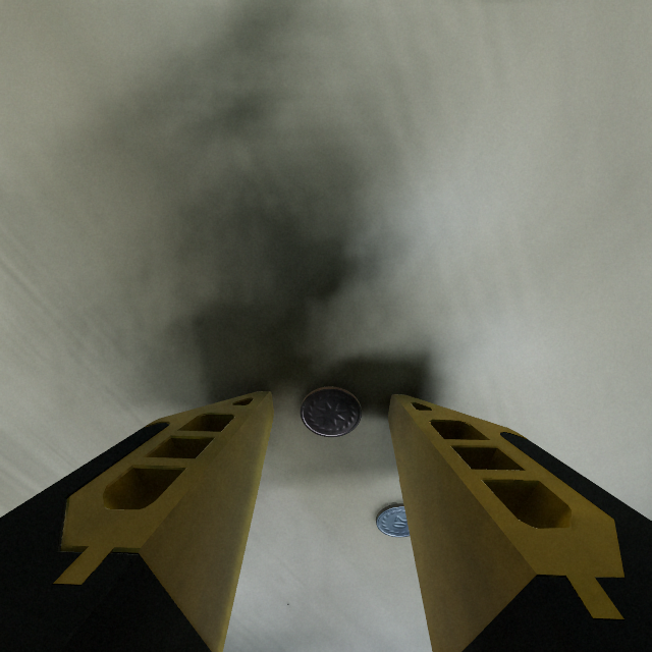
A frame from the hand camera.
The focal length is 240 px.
**Where along the depth axis is the coin at pixel 324,421, counting from the camera?
A: 204 millimetres
B: 95 millimetres
C: 300 millimetres
D: 140 millimetres**
B

**Along the viewing direction, how far away is the point at 486,458?
A: 58 millimetres
B: 39 millimetres**
A

**whats closer to the camera the point at 229,146 or the point at 381,606
A: the point at 381,606
B: the point at 229,146**
B

**Is the point at 563,437 in front of the point at 496,259, as seen from the camera?
A: No
B: Yes**
A

**What's the range from the camera to the point at 504,218?
A: 211 millimetres
B: 120 millimetres
C: 68 millimetres
D: 371 millimetres**
C

**Can you tell how far the point at 499,202 is from the camera?
A: 124 millimetres
B: 231 millimetres
C: 428 millimetres
D: 67 millimetres**
D

**Find the distance between the coin at pixel 324,421 and the point at 229,146.
A: 45 millimetres
B: 95 millimetres**
B

**how far apart the point at 486,458 and the point at 504,218
A: 65 millimetres
B: 9 millimetres
C: 34 millimetres
D: 18 millimetres**
A

